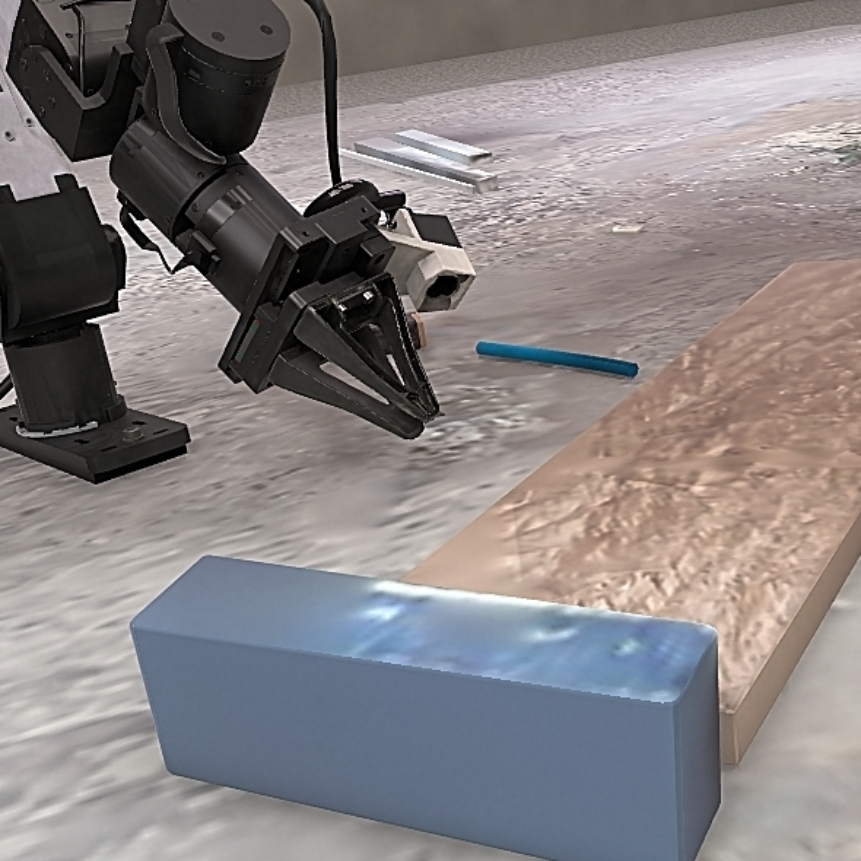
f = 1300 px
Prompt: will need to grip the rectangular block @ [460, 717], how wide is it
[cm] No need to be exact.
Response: 8 centimetres

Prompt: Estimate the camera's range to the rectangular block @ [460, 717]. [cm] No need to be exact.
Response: 37 centimetres

